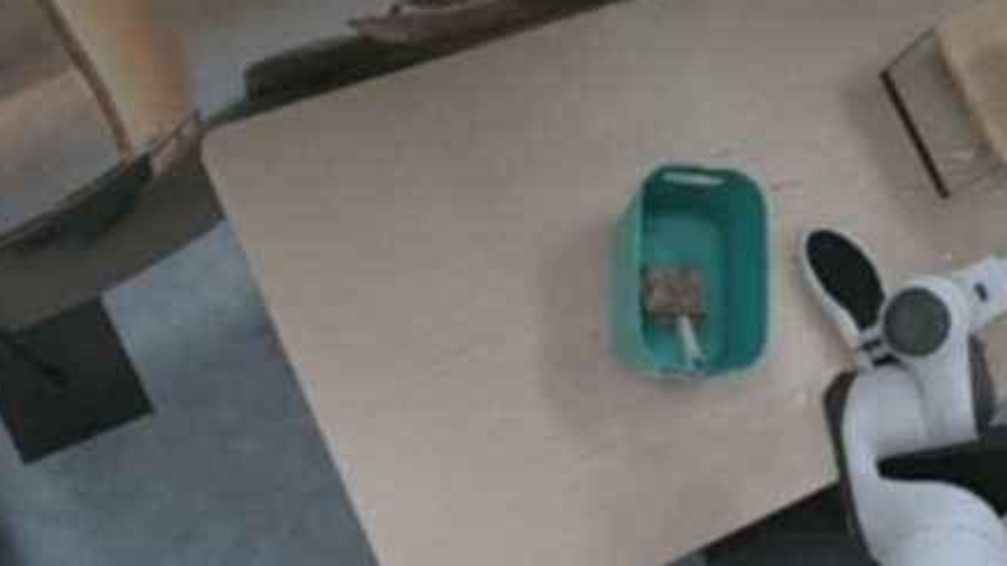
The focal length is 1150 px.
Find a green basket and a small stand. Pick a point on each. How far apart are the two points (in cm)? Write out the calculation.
Green basket: pixel (720, 251), depth ≈ 151.9 cm
Small stand: pixel (1003, 47), depth ≈ 149.9 cm
Offset across the image ≈ 45.3 cm
Depth offset = 151.9 - 149.9 = 2.0 cm
Total distance = √(offset across the image² + depth offset²) = √(45.3² + 2.0²) = 45.3 cm
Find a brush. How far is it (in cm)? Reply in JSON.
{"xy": [674, 288], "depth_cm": 145.8}
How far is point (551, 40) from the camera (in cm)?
149.4
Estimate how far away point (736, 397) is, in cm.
150.9
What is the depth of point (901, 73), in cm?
164.2
